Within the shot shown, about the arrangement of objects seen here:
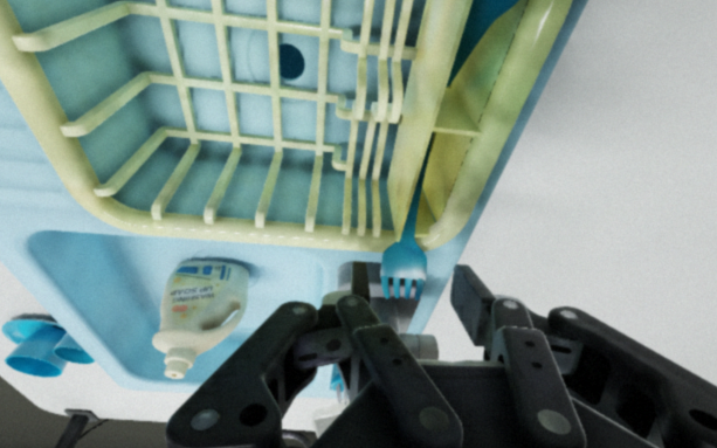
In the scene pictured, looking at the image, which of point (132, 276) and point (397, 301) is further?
point (132, 276)

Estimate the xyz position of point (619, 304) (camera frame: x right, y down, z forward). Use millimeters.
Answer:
(310, 96, 400)

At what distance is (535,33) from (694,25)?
180mm

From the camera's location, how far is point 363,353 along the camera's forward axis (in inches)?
3.60

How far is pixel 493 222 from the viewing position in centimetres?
30.9

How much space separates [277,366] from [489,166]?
4.40 inches

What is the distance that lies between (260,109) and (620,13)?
0.21 m

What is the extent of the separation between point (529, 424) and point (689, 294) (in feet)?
1.54

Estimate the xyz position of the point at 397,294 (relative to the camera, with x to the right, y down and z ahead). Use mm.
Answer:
(21, 38, 182)

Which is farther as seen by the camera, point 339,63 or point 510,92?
point 339,63

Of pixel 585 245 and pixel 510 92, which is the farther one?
pixel 585 245

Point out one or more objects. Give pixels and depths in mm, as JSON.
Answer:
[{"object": "detergent bottle", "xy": [192, 284], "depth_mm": 259}, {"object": "blue fork", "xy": [395, 262], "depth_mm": 175}, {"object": "yellow green dish rack", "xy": [454, 114], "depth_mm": 145}]

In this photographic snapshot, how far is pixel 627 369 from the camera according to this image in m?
0.10

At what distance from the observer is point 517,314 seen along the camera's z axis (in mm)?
117

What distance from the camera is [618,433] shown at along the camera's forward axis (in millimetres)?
74

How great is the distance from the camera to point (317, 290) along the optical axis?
11.97 inches

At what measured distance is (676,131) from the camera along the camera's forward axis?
250mm

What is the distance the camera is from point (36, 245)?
0.19m
